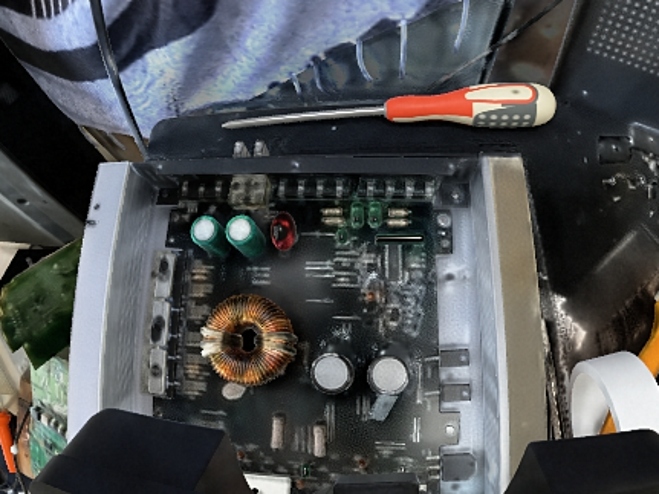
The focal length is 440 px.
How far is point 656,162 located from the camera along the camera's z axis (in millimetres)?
259

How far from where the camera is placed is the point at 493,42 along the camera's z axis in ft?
1.145

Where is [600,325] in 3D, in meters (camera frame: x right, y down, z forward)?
(0.167, 0.052, 0.239)

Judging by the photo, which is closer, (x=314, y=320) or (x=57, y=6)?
(x=314, y=320)

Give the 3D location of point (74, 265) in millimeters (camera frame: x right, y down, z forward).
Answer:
(-309, 26, 478)

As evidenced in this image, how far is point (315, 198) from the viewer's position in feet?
0.847

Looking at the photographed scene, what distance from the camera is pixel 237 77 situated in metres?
0.347

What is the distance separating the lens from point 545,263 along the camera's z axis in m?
0.254

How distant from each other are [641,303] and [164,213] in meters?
0.317

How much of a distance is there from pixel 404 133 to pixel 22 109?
405 millimetres

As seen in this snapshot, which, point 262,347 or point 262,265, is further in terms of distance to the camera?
point 262,265

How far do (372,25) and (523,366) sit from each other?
0.249m

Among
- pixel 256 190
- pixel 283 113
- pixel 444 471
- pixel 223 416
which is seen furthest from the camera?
pixel 283 113

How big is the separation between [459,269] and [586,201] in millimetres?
108

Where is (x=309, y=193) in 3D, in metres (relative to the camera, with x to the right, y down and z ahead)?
(-0.012, -0.031, 0.255)

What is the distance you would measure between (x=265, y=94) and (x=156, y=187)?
8.53 inches

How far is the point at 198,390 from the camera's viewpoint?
9.40 inches

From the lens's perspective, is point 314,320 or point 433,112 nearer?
point 314,320

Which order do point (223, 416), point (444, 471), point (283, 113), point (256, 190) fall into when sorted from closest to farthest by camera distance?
point (444, 471) < point (223, 416) < point (256, 190) < point (283, 113)

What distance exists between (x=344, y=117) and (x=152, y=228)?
5.76 inches

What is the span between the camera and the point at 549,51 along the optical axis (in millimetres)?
413

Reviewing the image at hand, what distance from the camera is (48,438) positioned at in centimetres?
47.3

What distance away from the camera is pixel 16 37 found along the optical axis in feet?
1.040
